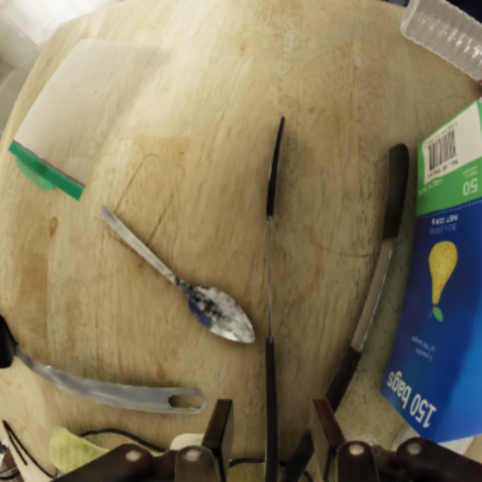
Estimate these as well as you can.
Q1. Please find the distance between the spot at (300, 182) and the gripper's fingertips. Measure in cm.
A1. roughly 14.5 cm

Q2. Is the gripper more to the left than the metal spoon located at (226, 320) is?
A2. no

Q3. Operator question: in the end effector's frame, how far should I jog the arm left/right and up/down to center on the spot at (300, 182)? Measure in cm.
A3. 2.2 cm to the right, 12.9 cm up

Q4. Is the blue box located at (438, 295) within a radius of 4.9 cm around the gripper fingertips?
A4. no

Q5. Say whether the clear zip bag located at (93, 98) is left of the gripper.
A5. yes

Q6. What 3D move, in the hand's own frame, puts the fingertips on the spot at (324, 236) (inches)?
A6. 1.5 in to the right, 3.6 in up, 2.4 in forward

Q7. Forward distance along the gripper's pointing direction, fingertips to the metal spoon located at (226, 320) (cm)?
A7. roughly 6.0 cm

